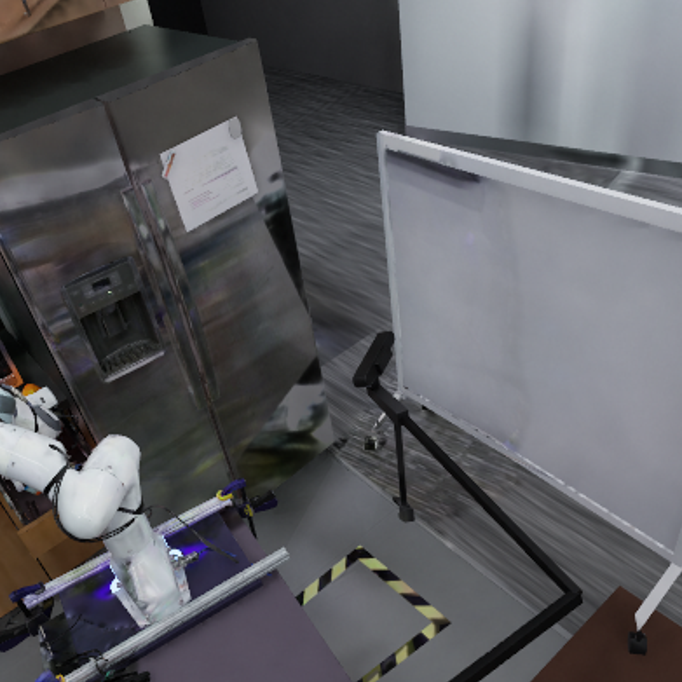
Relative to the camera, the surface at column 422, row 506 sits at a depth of 9.2ft.
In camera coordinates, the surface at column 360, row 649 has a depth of 7.7ft.
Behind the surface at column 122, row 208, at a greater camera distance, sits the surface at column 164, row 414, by 1.3ft.
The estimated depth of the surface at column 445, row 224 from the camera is 7.6ft.
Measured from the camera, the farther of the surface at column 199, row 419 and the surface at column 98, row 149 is the surface at column 199, row 419.
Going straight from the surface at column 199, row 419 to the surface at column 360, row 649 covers 3.2ft.
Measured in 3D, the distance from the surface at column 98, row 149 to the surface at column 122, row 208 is 0.6ft.
